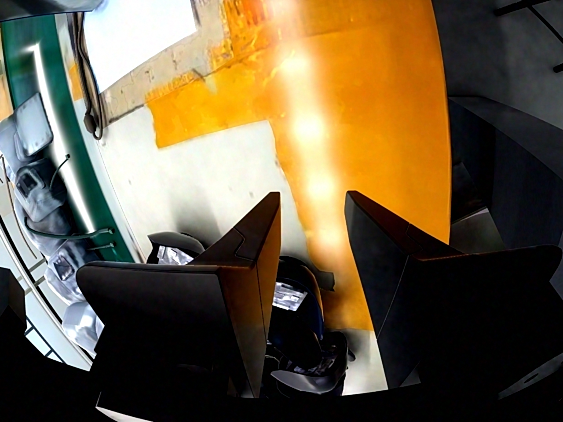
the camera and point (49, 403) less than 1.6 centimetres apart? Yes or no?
no
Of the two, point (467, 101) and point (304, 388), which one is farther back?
point (467, 101)
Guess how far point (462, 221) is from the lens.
approximately 67.5 centimetres
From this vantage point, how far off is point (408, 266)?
approximately 6.1 centimetres
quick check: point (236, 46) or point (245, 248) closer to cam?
point (245, 248)
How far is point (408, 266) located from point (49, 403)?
approximately 8.8 centimetres
